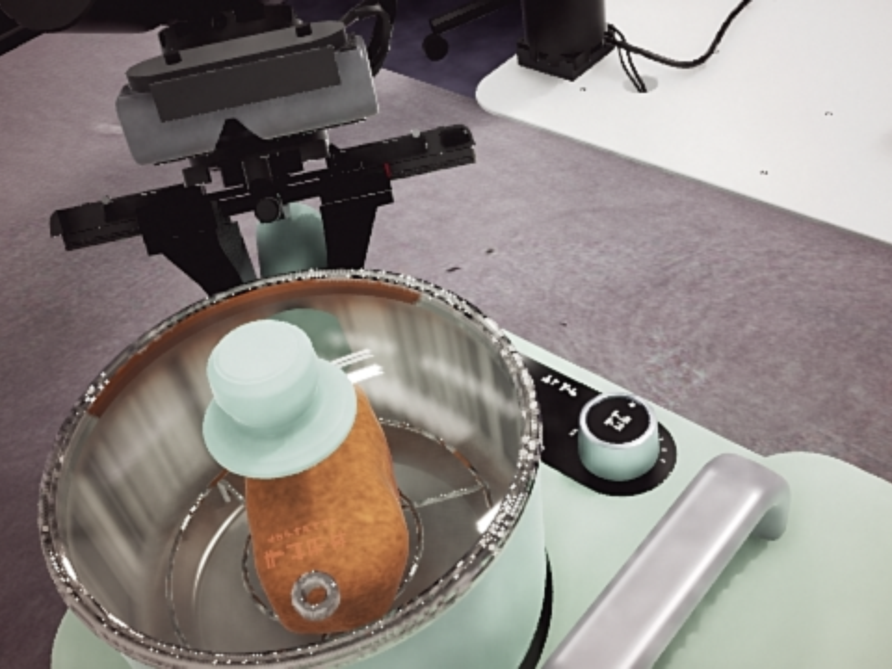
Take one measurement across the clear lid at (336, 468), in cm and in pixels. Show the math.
Real size ≈ 15.9 cm
Edge pixels: (44, 468), (538, 468)
Size in the image = 538 − 44 = 494 px
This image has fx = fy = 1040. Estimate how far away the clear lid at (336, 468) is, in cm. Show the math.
Depth = focal length × real size / size in the image = 1040 × 15.9 / 494 = 33.5 cm
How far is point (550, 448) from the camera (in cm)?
44.2
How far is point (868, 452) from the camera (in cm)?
49.3
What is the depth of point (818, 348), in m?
0.55
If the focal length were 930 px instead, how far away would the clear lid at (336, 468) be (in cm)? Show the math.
Depth = focal length × real size / size in the image = 930 × 15.9 / 494 = 29.9 cm
